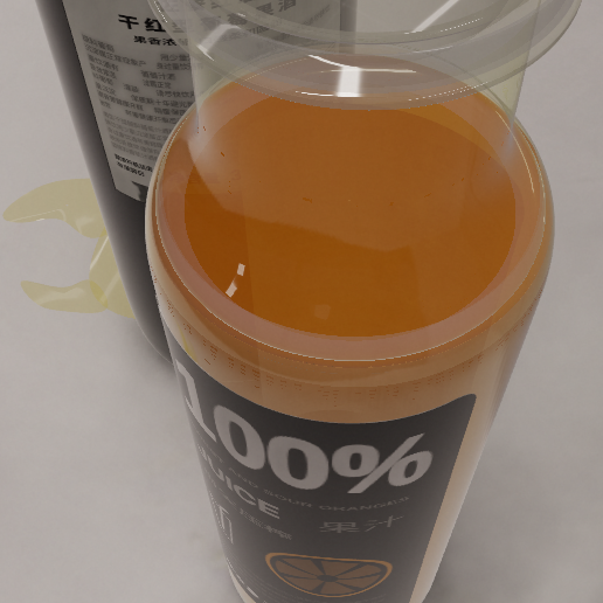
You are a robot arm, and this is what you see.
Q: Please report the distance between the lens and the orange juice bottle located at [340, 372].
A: about 10.3 centimetres
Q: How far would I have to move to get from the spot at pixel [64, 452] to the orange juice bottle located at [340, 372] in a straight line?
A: about 15.7 centimetres
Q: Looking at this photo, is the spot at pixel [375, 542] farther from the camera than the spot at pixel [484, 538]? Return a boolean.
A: false
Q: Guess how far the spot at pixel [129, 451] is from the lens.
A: about 24.1 centimetres
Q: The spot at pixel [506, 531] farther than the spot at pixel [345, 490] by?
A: about 9.9 centimetres
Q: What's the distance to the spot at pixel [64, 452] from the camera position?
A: about 24.1 centimetres
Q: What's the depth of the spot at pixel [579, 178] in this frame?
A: about 29.1 centimetres
